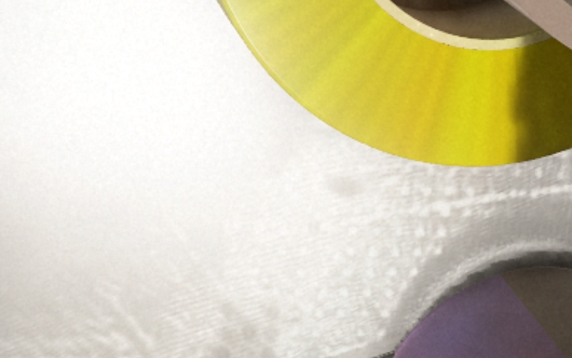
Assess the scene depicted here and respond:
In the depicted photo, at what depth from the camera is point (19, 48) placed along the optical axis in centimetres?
25.3

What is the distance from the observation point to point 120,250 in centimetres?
27.4

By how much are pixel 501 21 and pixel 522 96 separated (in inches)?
0.90

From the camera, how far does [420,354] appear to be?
0.286 metres

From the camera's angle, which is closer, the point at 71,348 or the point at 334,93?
the point at 334,93

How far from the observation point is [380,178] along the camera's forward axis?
280mm

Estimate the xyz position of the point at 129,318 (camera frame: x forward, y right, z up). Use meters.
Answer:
(0.281, -0.043, -0.038)

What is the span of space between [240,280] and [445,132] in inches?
3.14

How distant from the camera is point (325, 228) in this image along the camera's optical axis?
0.926 feet

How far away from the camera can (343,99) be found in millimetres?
227

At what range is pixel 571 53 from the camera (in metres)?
0.233

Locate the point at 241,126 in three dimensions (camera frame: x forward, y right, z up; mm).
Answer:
(269, -12, 14)

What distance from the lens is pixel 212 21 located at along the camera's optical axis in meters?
0.259

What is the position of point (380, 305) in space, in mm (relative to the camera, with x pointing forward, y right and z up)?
(293, 27, -36)

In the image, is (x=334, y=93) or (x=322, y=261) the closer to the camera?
(x=334, y=93)

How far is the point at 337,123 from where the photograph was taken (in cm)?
22.9

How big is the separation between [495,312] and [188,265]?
0.280 feet

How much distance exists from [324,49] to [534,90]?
5.1cm

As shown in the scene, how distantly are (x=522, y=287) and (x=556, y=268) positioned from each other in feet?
0.054

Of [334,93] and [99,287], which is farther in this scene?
[99,287]

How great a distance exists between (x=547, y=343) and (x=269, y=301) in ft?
0.251
